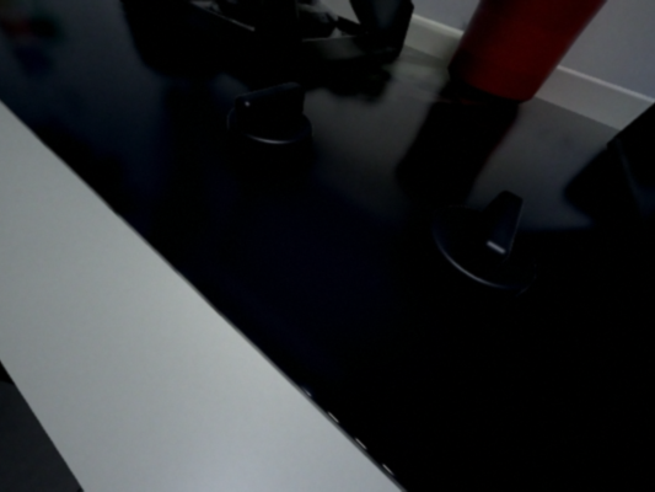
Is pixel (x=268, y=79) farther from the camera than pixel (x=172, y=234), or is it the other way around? Pixel (x=268, y=79) is further.
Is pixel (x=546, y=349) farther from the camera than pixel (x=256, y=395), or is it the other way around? Pixel (x=546, y=349) is further.
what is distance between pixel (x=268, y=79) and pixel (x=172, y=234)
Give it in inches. It comes to 6.3 in.
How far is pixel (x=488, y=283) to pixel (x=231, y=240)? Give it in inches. roughly 3.7 in
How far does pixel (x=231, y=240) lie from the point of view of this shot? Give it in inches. The depth is 3.8 in.
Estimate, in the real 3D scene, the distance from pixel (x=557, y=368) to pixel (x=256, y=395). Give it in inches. roughly 4.0 in
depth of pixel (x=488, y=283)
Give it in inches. Pixel (x=488, y=283) sits about 3.6 in away.
